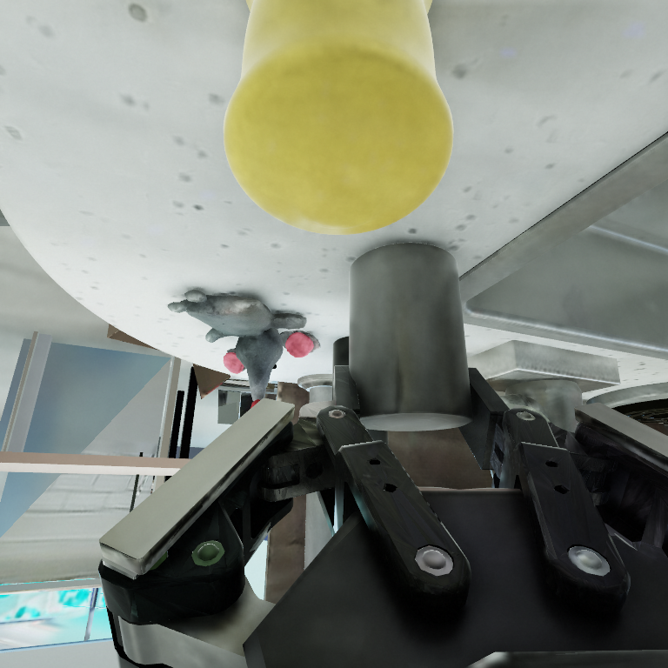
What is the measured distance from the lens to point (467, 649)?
6.2 cm

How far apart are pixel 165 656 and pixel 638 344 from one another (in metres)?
0.28

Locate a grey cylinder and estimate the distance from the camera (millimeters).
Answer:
(389,283), 150 millimeters

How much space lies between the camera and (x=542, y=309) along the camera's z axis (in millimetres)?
229

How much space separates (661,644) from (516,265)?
0.420 feet

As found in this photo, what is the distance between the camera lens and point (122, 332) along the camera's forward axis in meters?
1.49

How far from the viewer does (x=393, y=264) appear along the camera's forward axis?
0.15 m

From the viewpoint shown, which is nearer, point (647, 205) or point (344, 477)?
point (344, 477)

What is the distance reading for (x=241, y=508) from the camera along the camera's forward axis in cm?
9.7

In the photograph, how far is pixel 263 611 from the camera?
0.07 metres

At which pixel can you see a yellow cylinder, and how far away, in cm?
(361,124), 5.1 cm

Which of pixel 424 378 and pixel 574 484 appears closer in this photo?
pixel 574 484

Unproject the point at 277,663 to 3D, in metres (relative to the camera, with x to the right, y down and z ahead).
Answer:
(-0.008, 0.046, 0.060)

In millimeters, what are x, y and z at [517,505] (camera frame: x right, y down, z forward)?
(39, 36, 91)

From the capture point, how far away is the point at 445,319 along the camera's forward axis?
147 mm

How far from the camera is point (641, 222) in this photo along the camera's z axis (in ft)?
0.84

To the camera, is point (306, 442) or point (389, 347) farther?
point (389, 347)

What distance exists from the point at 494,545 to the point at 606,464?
0.06 metres

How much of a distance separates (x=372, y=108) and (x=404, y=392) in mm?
98
